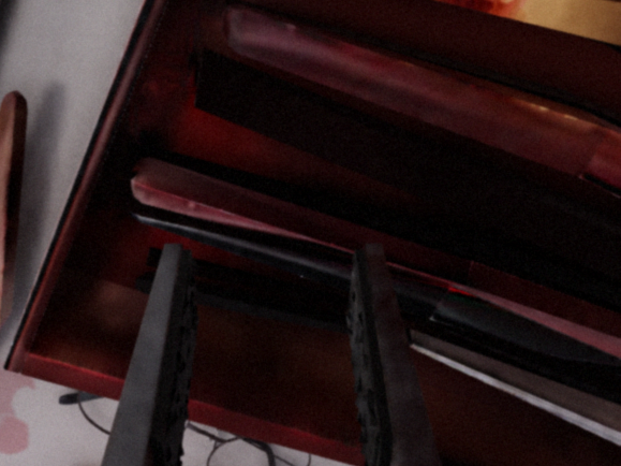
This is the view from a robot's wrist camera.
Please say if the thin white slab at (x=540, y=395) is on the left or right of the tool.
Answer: right
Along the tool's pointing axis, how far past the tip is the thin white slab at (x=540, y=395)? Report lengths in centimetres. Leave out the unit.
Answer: 8.7
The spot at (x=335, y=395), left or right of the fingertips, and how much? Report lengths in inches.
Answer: right by 1.0
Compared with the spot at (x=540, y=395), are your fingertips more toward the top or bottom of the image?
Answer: Top
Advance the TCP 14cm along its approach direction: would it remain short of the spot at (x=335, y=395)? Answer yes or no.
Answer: No
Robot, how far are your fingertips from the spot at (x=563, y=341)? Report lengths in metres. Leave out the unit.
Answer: 0.202
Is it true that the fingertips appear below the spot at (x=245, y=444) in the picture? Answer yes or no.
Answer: No
